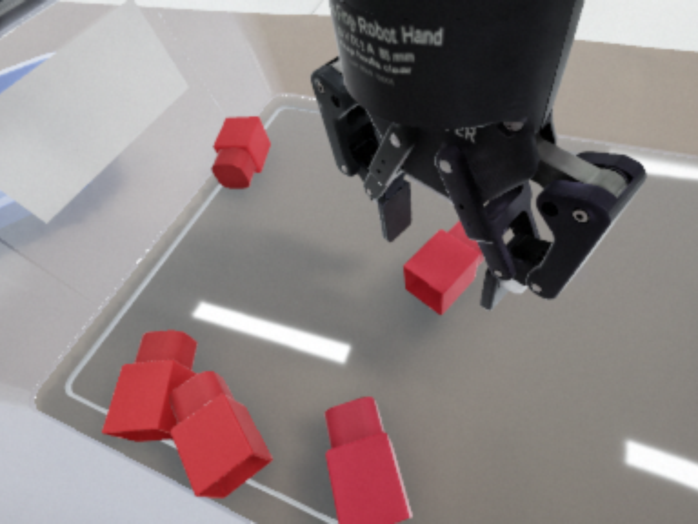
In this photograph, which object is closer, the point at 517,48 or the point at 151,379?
the point at 517,48

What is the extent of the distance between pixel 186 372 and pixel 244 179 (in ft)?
0.536

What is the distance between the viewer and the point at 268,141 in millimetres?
369

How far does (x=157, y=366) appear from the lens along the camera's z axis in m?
0.236

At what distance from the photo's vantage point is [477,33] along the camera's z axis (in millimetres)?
90

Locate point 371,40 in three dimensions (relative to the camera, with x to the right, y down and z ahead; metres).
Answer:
(0.006, -0.058, 0.102)

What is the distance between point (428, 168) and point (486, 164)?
0.032 metres

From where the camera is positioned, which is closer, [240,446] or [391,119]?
[391,119]

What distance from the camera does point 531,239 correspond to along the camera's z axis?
162 mm

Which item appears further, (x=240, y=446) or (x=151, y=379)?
(x=151, y=379)

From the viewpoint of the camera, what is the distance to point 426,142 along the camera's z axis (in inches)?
6.02

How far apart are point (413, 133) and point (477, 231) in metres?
0.047

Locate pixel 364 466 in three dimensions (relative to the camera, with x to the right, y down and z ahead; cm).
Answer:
(0.8, 9.7, 18.7)

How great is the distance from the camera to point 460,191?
146mm

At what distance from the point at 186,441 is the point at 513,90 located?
21.6 cm

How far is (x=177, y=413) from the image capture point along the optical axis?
222mm

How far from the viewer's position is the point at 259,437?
0.227m
